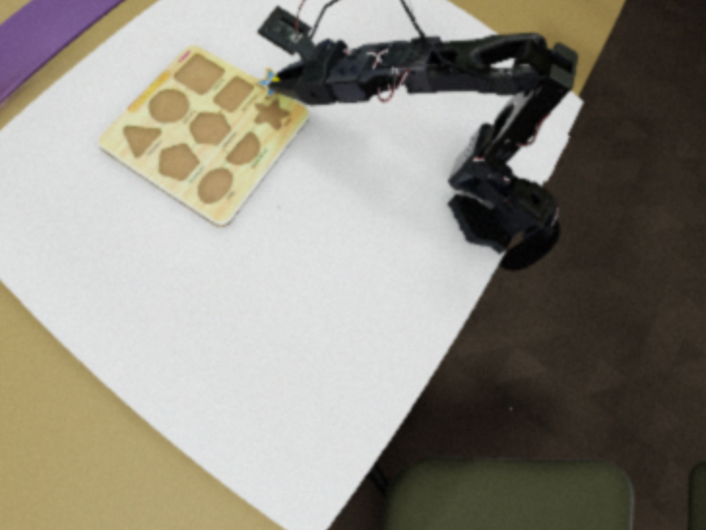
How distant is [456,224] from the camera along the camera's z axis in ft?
2.174

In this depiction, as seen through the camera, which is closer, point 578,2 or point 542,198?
point 542,198

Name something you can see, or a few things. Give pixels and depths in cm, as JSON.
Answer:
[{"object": "wooden shape puzzle board", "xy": [224, 119], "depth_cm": 63.1}]

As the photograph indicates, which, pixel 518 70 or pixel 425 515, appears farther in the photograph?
pixel 425 515

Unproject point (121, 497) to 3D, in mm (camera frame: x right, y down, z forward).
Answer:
(-221, 233, 495)

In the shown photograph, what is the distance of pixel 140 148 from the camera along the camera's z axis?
0.596 m

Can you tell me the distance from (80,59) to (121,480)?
1.686 ft

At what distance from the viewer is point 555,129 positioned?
29.61 inches

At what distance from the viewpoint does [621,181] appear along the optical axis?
68.46 inches

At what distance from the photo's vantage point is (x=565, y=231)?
1616 millimetres

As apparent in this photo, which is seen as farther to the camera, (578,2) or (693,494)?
(578,2)

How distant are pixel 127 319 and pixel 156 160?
0.587ft

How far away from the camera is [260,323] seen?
56.8 centimetres

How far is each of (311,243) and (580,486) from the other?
649 mm

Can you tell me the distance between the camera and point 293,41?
1.789 ft

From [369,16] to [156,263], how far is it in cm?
44.9

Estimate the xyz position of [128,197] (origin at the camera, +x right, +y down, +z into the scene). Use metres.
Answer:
(-0.242, -0.070, 0.581)

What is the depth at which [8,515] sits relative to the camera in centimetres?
45.9
